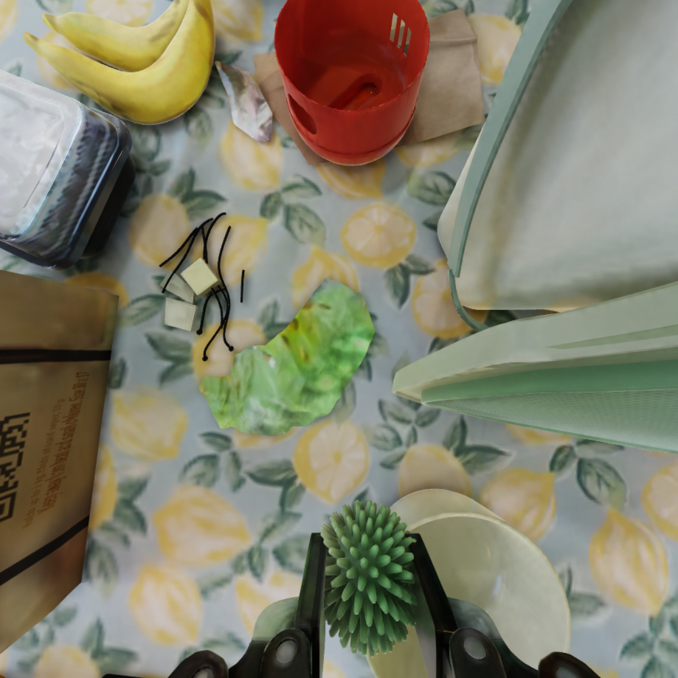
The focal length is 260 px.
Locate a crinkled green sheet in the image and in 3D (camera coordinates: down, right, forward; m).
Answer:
(275,398), at (0.054, -0.058, 0.245)

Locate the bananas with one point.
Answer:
[162, 57]

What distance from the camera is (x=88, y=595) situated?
26.2 cm

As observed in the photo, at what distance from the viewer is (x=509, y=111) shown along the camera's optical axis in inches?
4.01

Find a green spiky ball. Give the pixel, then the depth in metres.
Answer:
[370, 558], 0.094 metres

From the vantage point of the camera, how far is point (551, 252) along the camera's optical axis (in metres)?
0.118

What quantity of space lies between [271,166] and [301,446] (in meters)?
0.286

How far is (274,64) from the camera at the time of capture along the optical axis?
26.9 cm

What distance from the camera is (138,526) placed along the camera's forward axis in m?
0.262

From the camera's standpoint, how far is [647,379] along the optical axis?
7.1cm

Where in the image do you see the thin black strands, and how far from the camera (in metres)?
[232,349], 0.259 metres

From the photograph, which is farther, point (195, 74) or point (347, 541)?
point (195, 74)

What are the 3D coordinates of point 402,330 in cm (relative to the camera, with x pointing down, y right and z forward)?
(-0.9, 6.4, 25.6)

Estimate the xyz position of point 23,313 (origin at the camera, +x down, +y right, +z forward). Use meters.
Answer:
(-0.019, -0.233, 0.198)

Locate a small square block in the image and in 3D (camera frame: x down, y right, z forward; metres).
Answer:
(180, 317), at (-0.022, -0.157, 0.264)

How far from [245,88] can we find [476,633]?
1.327 feet

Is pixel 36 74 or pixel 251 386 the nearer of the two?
pixel 251 386

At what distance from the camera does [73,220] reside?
0.742 ft

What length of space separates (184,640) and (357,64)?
0.576 meters

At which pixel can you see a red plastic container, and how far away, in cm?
(328, 78), 25.0 cm

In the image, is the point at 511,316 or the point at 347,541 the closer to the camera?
the point at 347,541

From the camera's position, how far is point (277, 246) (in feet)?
0.871

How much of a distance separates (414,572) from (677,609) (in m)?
0.354
